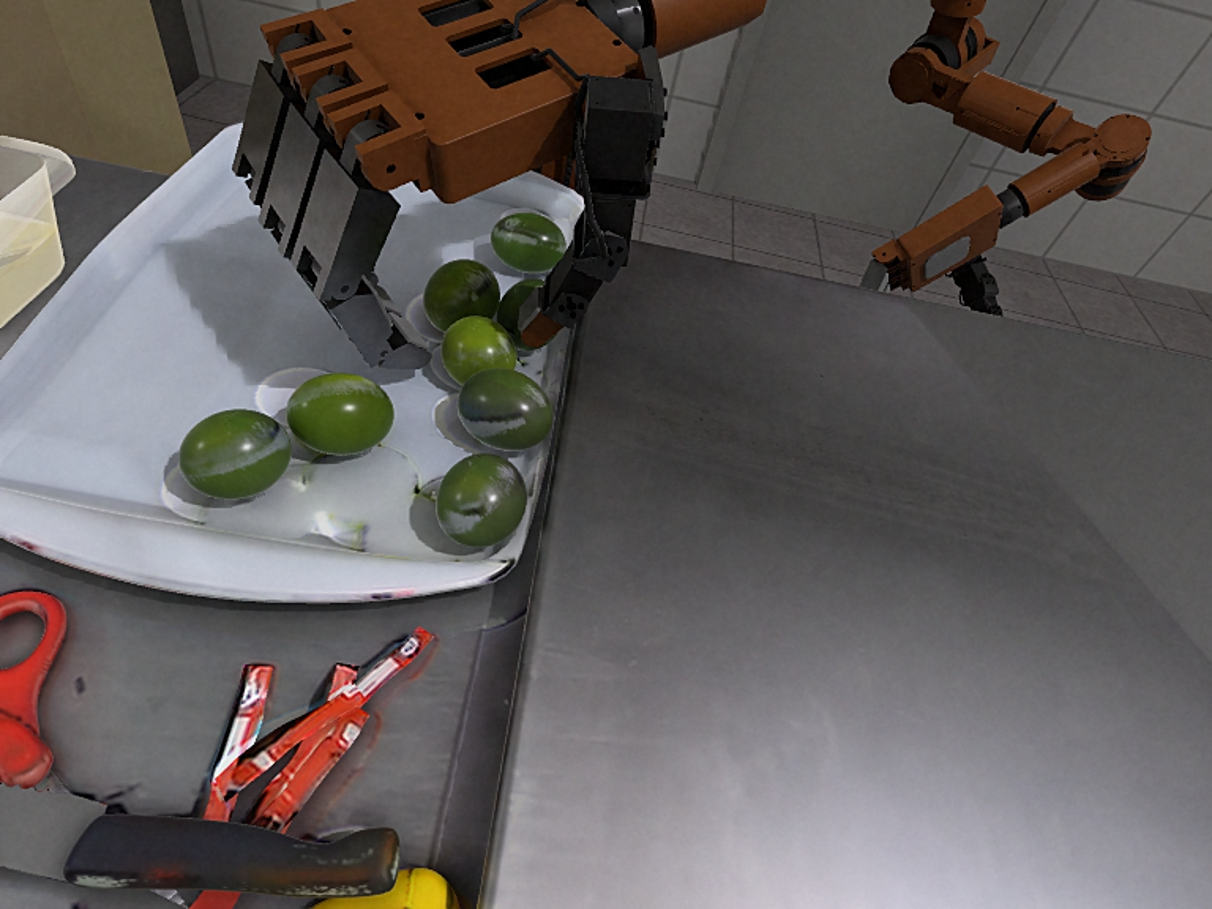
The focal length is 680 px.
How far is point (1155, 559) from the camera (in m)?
0.43
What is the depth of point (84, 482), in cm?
36.6
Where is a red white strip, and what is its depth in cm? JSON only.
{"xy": [254, 682], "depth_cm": 31.8}
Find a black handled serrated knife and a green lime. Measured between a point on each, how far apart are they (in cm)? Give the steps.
Black handled serrated knife: at (139, 845), depth ~ 25.7 cm
Green lime: at (232, 464), depth ~ 34.6 cm
Difference across the image ~ 14.2 cm
Depth difference = 34.6 - 25.7 = 8.9 cm
Total distance = sqrt(difference across the image**2 + depth difference**2) = sqrt(14.2**2 + 8.9**2) = 16.8 cm
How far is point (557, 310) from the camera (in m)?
0.41
